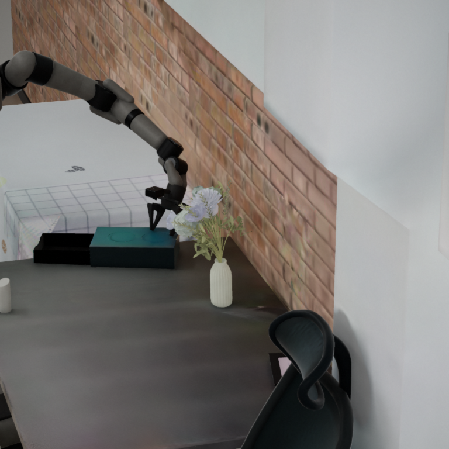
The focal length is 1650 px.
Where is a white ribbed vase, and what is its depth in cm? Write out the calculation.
Location: (217, 284)
Opposite edges: (210, 282), (232, 282)
Size in pixels = 232 − 210 = 22 px
True size ≈ 5.9 cm
Depth = focal length × true size / size in pixels = 1650 × 5.9 / 22 = 442.5 cm
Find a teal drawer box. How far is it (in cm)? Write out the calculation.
Location: (116, 252)
Opposite edges: (35, 246), (179, 248)
Size in pixels = √((179 − 35)² + (248 − 246)²) = 144 px
True size ≈ 43.6 cm
Depth = focal length × true size / size in pixels = 1650 × 43.6 / 144 = 499.6 cm
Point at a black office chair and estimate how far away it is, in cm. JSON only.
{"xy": [299, 406], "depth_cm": 360.5}
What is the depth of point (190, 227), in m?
4.397
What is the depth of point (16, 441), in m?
5.099
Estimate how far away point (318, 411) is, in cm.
352.4
